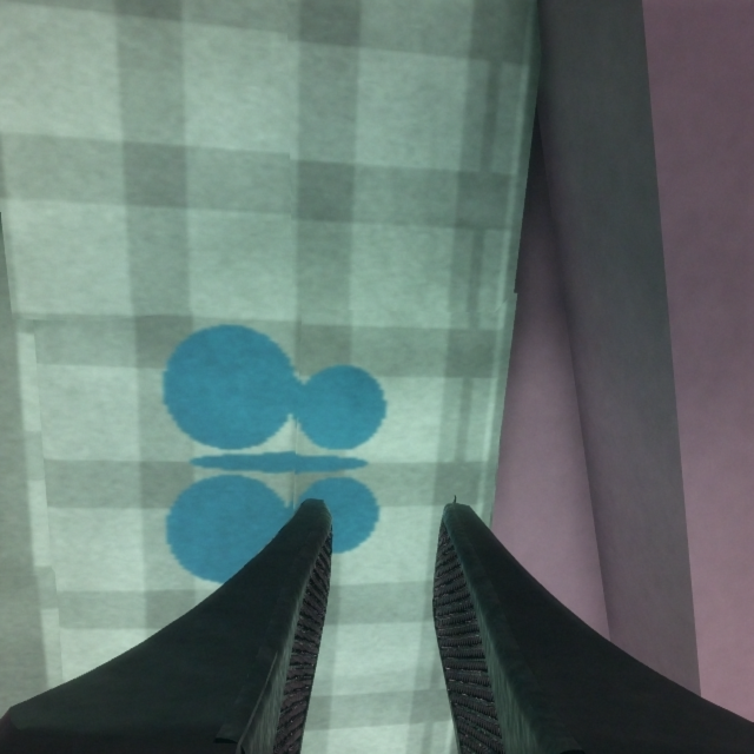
Query: My fingers vs the spot at 171,455: how far apart, left to right (centimeters)? Digits only. Count right as positive.
Result: -5.7
Query: my fingertips and the spot at 725,64, less than 15 centimeters apart?
Result: Yes.
Query: what correction lines the end effector up with the spot at 164,72? horizontal and vertical
I need it in centimeters. Digits only. Count right and down as positive.
Result: (-5.0, -9.1)
Query: How far is the spot at 164,72 in front of your fingers, counting only the gripper's forward direction (centimeters)? Digits only.
Result: 4.6
Query: Looking down the gripper's axis, how far ahead of the tips is the spot at 171,455 (centimeters)? Digits only.
Result: 4.1
